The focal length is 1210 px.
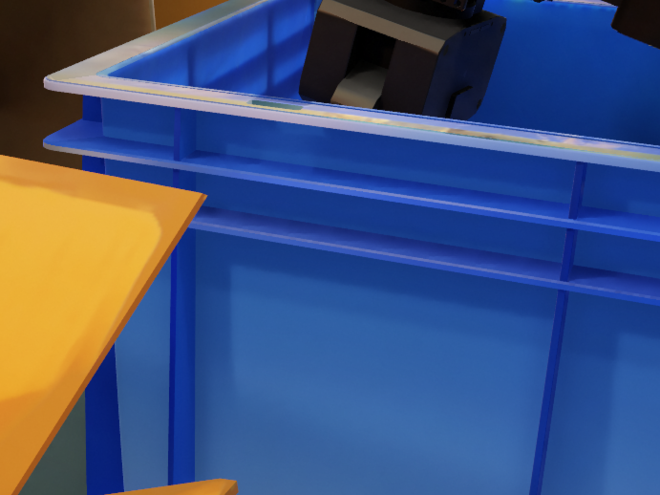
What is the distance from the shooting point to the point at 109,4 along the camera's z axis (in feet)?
2.663

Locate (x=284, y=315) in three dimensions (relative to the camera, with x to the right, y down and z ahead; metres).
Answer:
(-0.018, 0.027, 0.471)

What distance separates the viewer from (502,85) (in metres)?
0.685

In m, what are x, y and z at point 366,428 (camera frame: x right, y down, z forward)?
(0.014, 0.071, 0.479)

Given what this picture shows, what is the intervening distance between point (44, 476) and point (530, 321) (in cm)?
27.6

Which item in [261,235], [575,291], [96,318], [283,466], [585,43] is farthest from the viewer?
[585,43]

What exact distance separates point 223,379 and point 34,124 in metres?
0.432

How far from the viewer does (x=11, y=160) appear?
339 mm

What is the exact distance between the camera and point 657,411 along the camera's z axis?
0.439 meters

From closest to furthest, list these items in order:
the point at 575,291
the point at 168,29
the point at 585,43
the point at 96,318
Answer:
the point at 96,318 < the point at 575,291 < the point at 168,29 < the point at 585,43

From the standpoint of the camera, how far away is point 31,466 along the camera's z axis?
319 mm

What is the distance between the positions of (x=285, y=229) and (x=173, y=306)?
0.181 feet

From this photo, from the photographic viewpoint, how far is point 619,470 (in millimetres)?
453

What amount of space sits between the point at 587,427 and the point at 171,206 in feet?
0.679

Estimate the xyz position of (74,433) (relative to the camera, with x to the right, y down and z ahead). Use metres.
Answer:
(-0.134, 0.098, 0.634)

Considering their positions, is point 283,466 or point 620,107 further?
point 620,107

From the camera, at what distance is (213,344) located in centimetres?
48.6

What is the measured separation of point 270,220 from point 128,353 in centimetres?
9.5

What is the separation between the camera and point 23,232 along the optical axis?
0.333 meters

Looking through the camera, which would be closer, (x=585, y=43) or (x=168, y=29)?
(x=168, y=29)

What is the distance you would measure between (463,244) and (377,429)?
8.8 centimetres

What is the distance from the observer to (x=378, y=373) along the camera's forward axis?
0.468 m

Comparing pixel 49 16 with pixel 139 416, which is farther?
pixel 49 16
